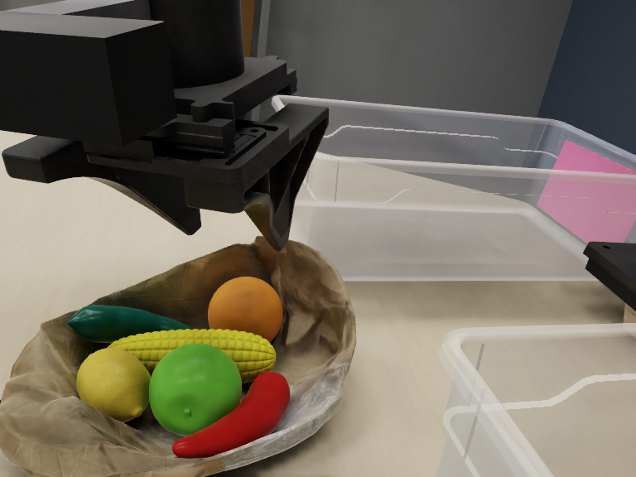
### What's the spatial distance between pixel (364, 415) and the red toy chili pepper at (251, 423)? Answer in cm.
8.2cm

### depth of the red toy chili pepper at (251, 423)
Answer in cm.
26.4cm

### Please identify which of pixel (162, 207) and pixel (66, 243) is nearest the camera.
pixel (162, 207)

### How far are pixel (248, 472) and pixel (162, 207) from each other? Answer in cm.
13.7cm

